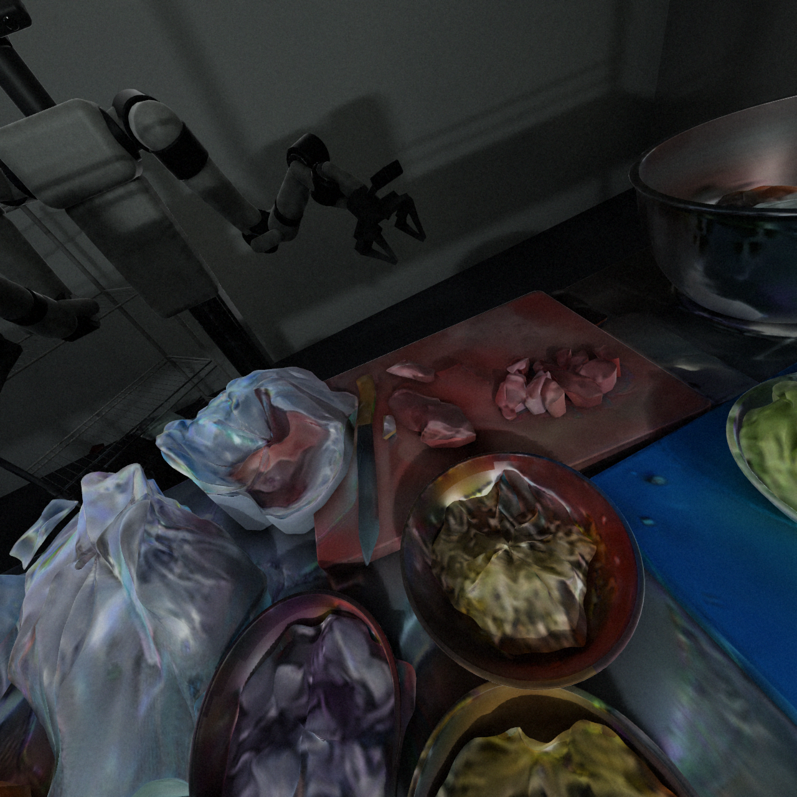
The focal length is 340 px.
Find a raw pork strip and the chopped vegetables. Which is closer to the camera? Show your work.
Raw pork strip: at (402, 367), depth ≈ 52.4 cm
Chopped vegetables: at (482, 552), depth ≈ 29.5 cm
Compare the depths: 29.5 < 52.4
Closer: chopped vegetables
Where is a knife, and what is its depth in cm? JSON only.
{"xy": [365, 531], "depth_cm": 36.7}
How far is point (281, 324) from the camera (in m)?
2.234
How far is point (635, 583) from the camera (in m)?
0.233
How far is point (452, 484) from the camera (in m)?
0.342
